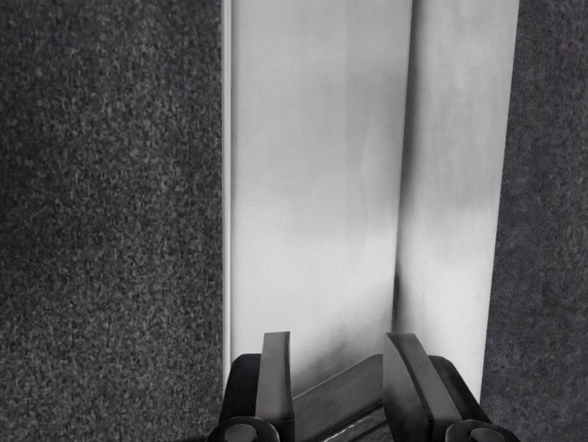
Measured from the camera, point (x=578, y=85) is 110 cm away.
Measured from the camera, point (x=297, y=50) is 17 cm away.
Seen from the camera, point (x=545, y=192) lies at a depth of 113 cm.
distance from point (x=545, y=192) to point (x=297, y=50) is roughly 112 cm
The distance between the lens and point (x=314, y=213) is 18 cm.
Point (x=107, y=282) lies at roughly 94 cm from the camera.
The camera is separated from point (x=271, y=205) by 18 cm.
